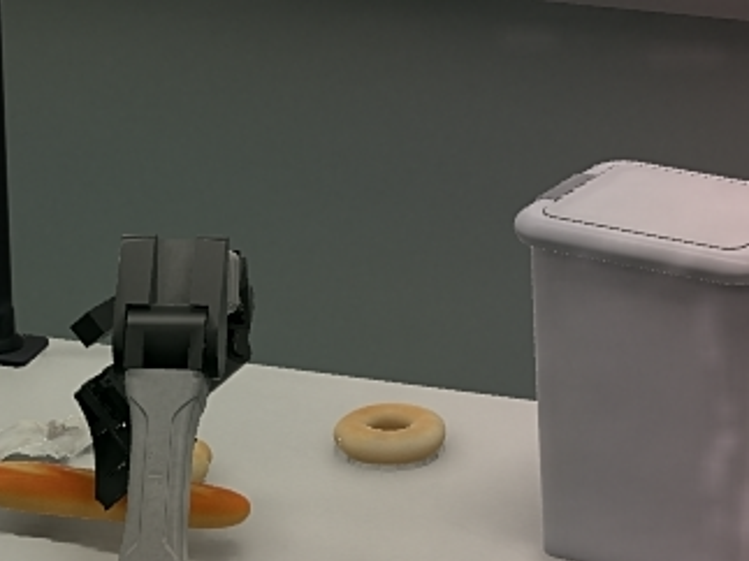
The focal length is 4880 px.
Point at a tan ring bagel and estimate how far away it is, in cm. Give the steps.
Pixel: (355, 430)
Opposite edges: (334, 434), (445, 434)
Apparent size = 445 − 334 = 111 px
True size ≈ 10.5 cm
Depth = focal length × true size / apparent size = 4880 × 10.5 / 111 = 461.6 cm
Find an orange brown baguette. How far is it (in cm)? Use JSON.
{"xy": [19, 476], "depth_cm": 451.1}
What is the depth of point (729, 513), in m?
4.307
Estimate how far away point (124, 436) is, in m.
4.426
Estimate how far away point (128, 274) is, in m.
4.120
